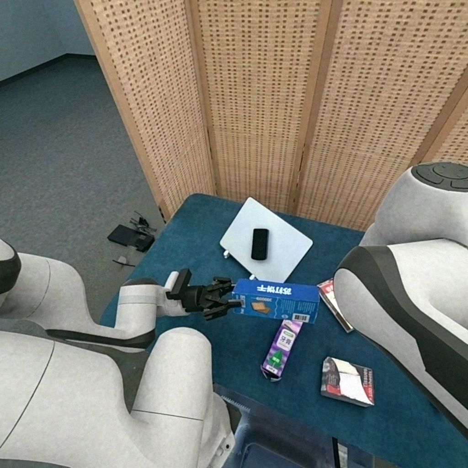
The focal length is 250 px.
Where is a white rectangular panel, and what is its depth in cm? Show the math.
Pixel: (249, 216)
Opposite edges: (246, 269), (282, 218)
Size in pixels = √((282 - 246)² + (269 - 218)²) = 62 px
Real size ≈ 22.4 cm
Distance from the camera = focal length × real size / size in pixels = 250 × 22.4 / 62 = 90.3 cm
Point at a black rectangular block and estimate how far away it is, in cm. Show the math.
Pixel: (262, 242)
Opposite edges: (258, 260), (261, 228)
Size in pixels = √((261 - 258)² + (260 - 228)²) = 32 px
Real size ≈ 11.0 cm
Distance from the camera = focal length × real size / size in pixels = 250 × 11.0 / 32 = 85.9 cm
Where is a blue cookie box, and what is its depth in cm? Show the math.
Pixel: (292, 305)
Opposite edges: (232, 295), (318, 305)
Size in pixels = √((318 - 232)² + (305 - 295)²) = 87 px
Real size ≈ 21.1 cm
Distance from the camera = focal length × real size / size in pixels = 250 × 21.1 / 87 = 60.6 cm
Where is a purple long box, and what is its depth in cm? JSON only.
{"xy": [286, 339], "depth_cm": 72.8}
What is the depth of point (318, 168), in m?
1.269
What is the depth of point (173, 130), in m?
1.023
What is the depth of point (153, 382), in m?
0.358
